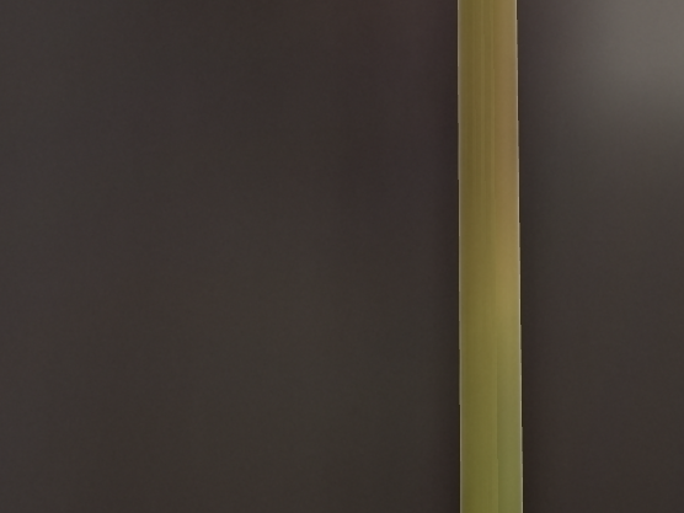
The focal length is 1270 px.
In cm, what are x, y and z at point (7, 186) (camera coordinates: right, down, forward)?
(-4.0, -0.8, 15.4)

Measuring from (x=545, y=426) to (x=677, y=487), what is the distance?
1.5 centimetres

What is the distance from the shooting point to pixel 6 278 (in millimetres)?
150

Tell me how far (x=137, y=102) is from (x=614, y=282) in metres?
0.061

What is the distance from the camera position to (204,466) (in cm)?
13.9

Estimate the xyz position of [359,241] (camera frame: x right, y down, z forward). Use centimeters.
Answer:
(0.2, -0.2, 14.7)

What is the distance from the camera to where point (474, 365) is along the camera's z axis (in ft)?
0.301

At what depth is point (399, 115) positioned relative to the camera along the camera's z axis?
0.152 m

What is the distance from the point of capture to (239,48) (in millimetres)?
157

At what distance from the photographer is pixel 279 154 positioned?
0.498 ft

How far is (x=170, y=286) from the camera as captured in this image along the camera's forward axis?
0.147 metres

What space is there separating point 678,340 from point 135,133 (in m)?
0.068

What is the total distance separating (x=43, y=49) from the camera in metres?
0.160

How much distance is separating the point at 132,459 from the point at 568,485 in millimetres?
48

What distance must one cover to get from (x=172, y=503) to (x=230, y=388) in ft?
0.047

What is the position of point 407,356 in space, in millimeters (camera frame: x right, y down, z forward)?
(7, 11, 141)

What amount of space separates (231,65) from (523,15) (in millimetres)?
36

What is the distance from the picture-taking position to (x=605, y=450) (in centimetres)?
13.5
